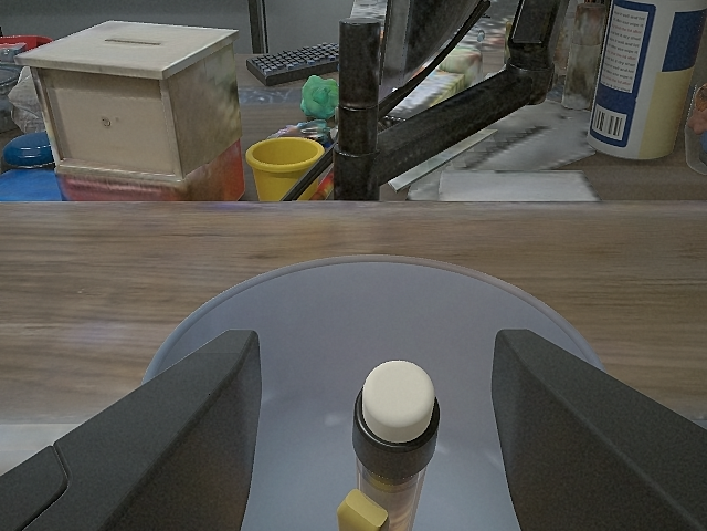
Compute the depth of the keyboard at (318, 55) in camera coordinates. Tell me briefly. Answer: The keyboard at (318, 55) sits about 117.6 centimetres away.
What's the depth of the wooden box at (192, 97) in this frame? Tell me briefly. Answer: Somewhere near 61.3 centimetres.
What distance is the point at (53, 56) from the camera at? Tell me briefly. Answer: Around 59.0 centimetres.
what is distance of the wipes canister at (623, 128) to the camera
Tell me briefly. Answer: 82.0 centimetres, roughly.
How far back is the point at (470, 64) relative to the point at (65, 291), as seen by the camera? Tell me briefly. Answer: Just about 58.4 centimetres.
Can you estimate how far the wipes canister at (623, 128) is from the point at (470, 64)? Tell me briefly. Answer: ~30.0 centimetres
